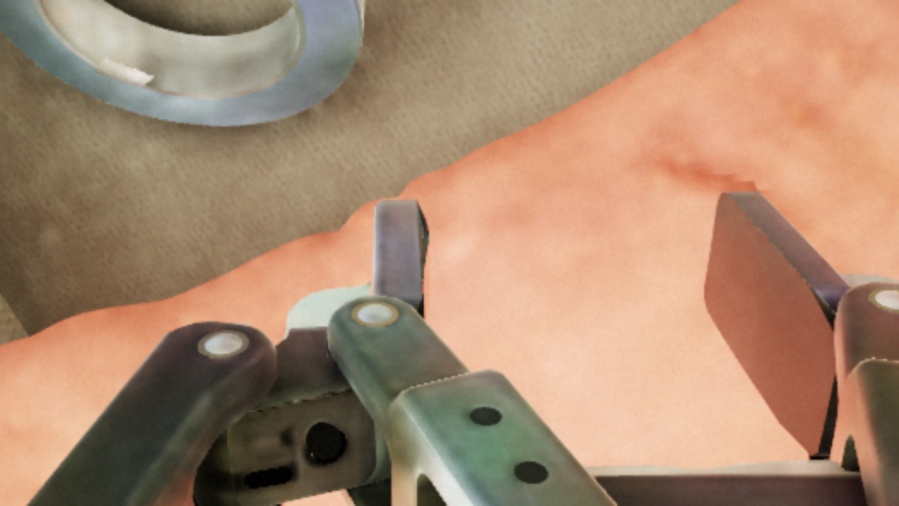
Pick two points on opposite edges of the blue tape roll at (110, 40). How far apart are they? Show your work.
Actual size ≈ 10.6 cm
Opposite edges: (8, 40), (362, 40)
Size in the image = 362 - 8 = 354 px
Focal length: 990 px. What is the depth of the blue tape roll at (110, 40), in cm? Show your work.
Distance from the camera = focal length * actual size / size in the image = 990 * 10.6 / 354 = 29.6 cm
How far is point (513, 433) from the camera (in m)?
0.09
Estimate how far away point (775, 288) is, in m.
0.14
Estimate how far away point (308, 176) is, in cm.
35.1
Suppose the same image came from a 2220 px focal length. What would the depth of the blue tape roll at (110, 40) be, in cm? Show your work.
Distance from the camera = focal length * actual size / size in the image = 2220 * 10.6 / 354 = 66.5 cm
